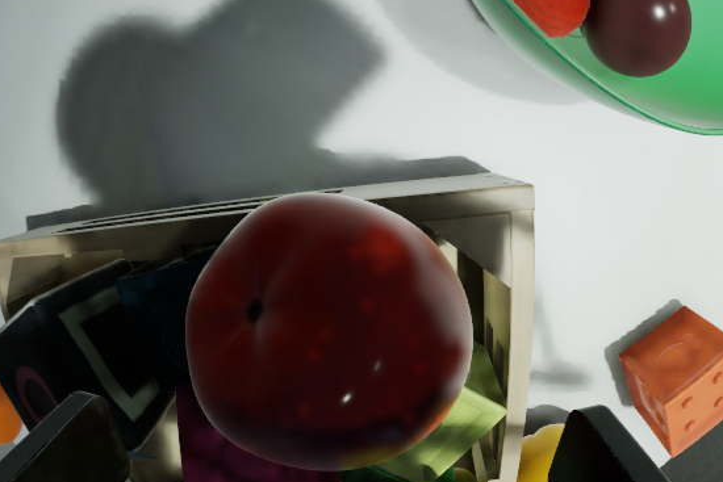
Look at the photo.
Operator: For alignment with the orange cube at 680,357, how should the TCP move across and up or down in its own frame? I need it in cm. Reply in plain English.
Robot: Aligning the claw with the orange cube at 680,357 in the gripper's own frame takes 17.1 cm right and 4.2 cm down.
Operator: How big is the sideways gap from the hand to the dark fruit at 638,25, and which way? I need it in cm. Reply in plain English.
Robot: The left/right gap between the gripper fingers and the dark fruit at 638,25 measures 10.7 cm right.
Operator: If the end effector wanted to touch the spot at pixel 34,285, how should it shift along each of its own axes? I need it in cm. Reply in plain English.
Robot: The fingertips will meet the spot at pixel 34,285 after a gripper-frame move of 20.0 cm left, 1.6 cm down and 10.2 cm forward.
